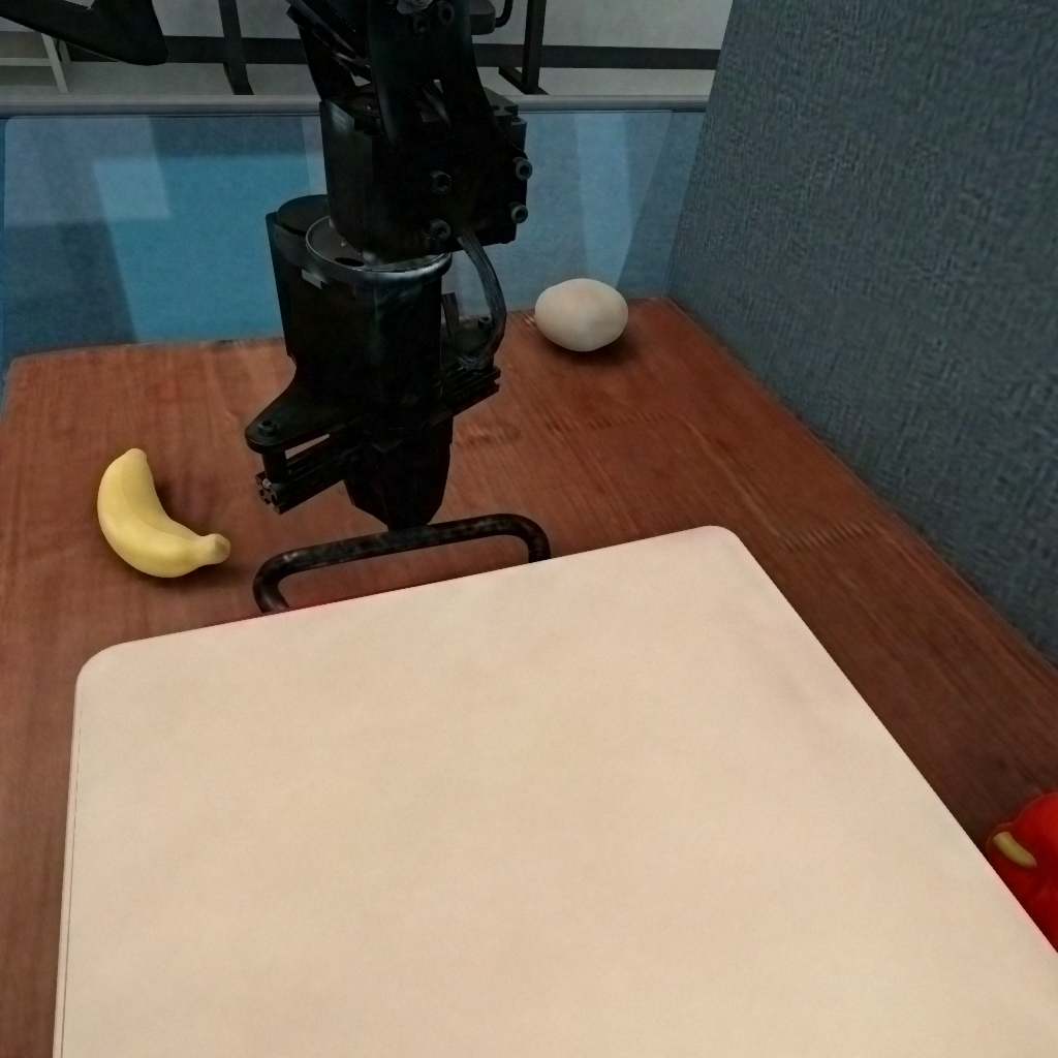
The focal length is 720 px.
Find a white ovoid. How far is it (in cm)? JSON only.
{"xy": [603, 310], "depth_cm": 41.1}
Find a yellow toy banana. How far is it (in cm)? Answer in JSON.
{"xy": [120, 506], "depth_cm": 27.9}
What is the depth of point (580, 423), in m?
0.385
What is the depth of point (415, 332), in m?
0.213
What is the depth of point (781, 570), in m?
0.322
